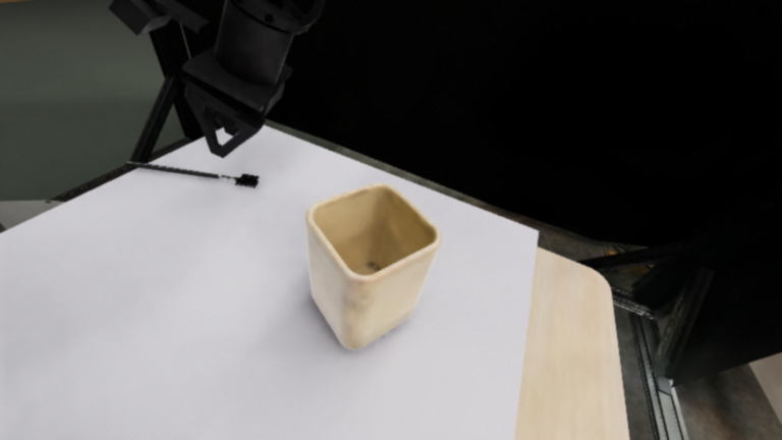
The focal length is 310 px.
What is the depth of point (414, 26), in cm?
122.8
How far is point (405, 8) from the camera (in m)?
1.212
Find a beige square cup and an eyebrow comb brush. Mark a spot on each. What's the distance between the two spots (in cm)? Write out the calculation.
Beige square cup: at (360, 296), depth ~ 19.9 cm
Eyebrow comb brush: at (249, 180), depth ~ 39.5 cm
Gap in the image plane ~ 18.9 cm
Depth gap = 39.5 - 19.9 = 19.6 cm
Total distance = sqrt(gap in the image plane**2 + depth gap**2) = sqrt(18.9**2 + 19.6**2) = 27.2 cm
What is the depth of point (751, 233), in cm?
91.8
